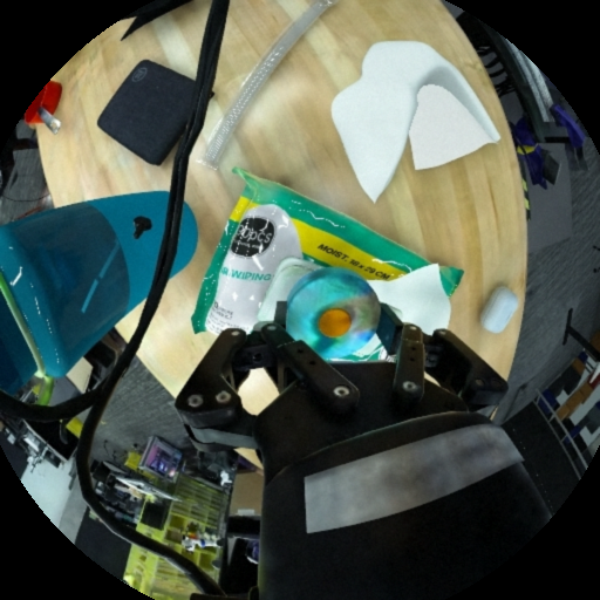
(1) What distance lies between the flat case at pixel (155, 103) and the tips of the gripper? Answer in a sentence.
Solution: The distance separating the flat case at pixel (155, 103) from the fingertips is 10.2in.
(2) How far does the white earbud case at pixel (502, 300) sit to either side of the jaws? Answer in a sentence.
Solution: With respect to the gripper tips, the lateral displacement of the white earbud case at pixel (502, 300) is 9.1in to the right.
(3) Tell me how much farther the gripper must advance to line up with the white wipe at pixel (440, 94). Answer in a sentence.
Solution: Along the tool axis, the white wipe at pixel (440, 94) sits beyond the tool tip by 1.7in.
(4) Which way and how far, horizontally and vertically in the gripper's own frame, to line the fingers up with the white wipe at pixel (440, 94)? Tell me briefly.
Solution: Go 4.7in to the right and 8.5in up.
